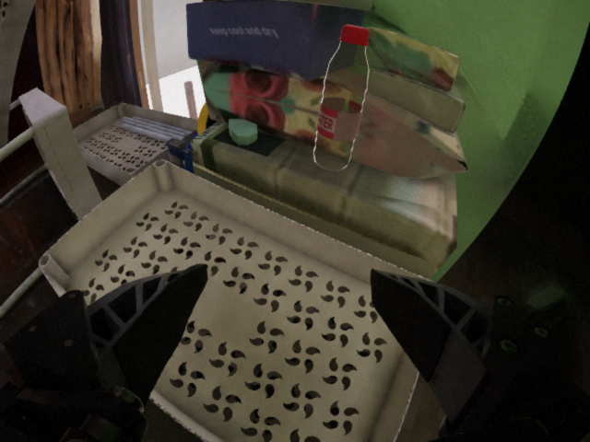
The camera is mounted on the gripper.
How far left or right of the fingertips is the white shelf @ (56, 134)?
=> left: 28.5 cm
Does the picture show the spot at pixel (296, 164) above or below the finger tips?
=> above
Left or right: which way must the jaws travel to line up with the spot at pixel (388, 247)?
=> right
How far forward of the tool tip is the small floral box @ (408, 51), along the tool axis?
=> 12.4 cm
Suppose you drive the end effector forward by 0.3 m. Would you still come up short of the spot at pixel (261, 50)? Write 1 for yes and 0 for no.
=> 0
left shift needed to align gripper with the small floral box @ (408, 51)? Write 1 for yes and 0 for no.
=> 0
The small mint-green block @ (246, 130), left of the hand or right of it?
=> left
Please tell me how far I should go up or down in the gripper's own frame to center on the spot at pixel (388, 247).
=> down: 3.3 cm
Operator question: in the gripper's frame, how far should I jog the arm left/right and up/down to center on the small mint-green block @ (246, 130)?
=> left: 4.5 cm, up: 9.1 cm
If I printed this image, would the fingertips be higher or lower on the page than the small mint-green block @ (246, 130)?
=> lower
